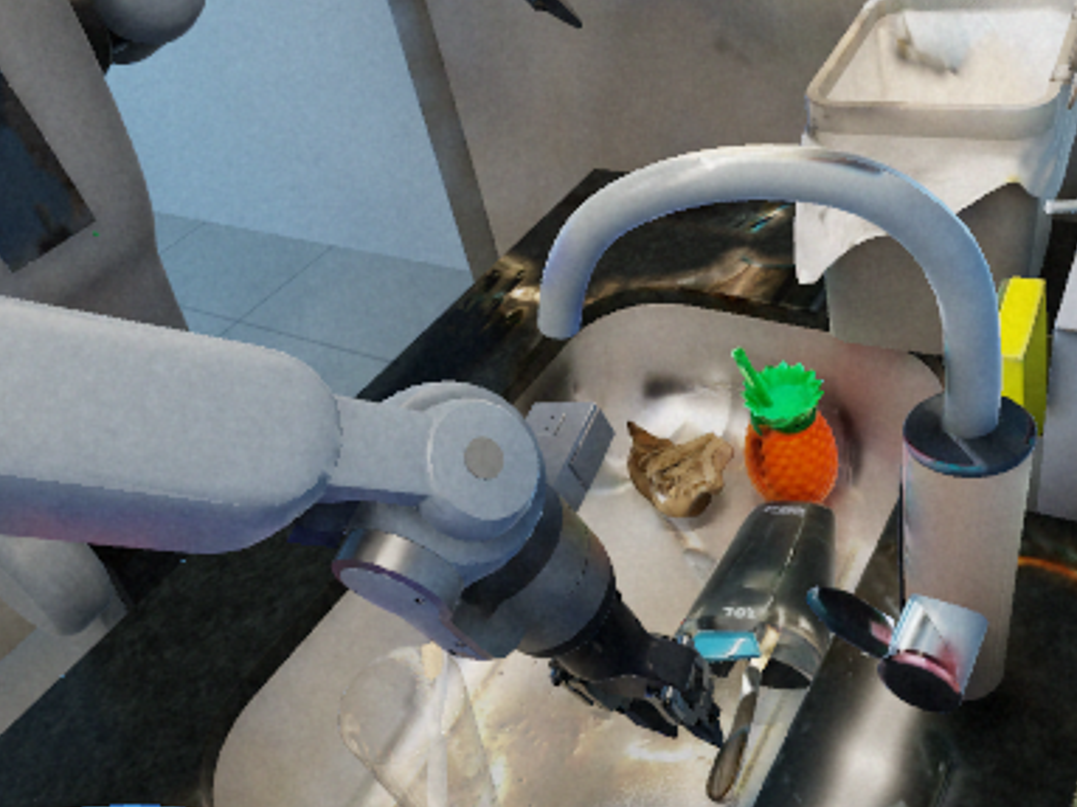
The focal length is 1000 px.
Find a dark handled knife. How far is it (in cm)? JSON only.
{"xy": [721, 769], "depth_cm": 68.5}
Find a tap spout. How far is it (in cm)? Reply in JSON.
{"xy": [971, 352], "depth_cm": 41.7}
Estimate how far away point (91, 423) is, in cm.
35.4
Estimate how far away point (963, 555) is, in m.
0.470
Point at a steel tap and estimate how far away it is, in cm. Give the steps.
Pixel: (934, 560)
Opposite edges: (897, 540), (1017, 551)
Apparent size = sqrt((1017 - 897)^2 + (551 - 540)^2) = 121 px
True size ≈ 5.6 cm
Depth = focal length * true size / apparent size = 1000 * 5.6 / 121 = 46.3 cm
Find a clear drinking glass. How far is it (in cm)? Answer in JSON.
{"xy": [383, 743], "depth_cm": 67.4}
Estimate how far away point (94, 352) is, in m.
0.363
